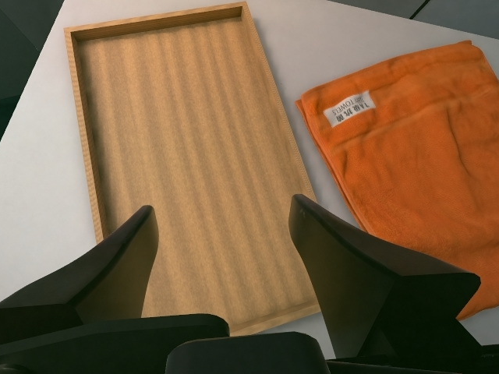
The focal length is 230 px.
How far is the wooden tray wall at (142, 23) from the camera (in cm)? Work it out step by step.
Real size ≈ 24.3 cm
Edges: (72, 34), (241, 9)
Size in the image = √((241 - 72)² + (34 - 9)²) = 171 px
Depth = focal length × real size / size in the image = 230 × 24.3 / 171 = 32.7 cm
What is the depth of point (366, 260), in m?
0.066
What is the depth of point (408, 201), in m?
0.315
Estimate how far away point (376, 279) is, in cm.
6.2
